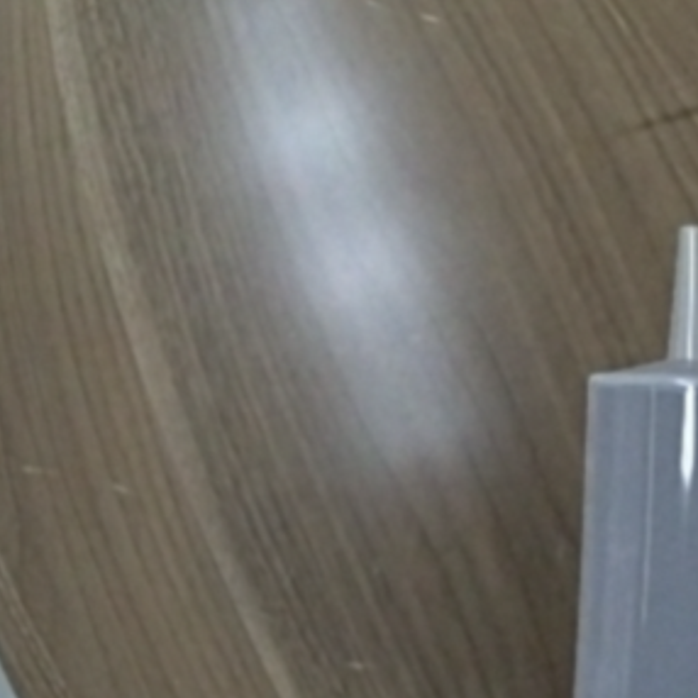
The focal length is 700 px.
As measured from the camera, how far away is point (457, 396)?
0.180 m

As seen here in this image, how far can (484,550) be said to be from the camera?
0.580ft

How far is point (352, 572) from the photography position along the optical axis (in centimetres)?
18.5

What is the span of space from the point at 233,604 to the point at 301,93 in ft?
0.483

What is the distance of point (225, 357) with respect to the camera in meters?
0.196

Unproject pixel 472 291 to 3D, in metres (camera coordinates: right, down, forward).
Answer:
(0.032, -0.015, 0.180)

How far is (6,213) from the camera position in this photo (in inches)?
8.58

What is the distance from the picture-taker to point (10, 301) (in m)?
0.216

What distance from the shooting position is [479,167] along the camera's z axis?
0.596 ft

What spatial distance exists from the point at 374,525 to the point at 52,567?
0.364ft

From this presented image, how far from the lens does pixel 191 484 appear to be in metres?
0.197

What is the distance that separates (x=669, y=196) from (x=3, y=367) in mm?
208

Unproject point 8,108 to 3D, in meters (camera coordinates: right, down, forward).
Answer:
(-0.122, -0.087, 0.221)

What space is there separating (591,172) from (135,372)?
14.0cm

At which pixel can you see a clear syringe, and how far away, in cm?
[667,491], 12.4 cm
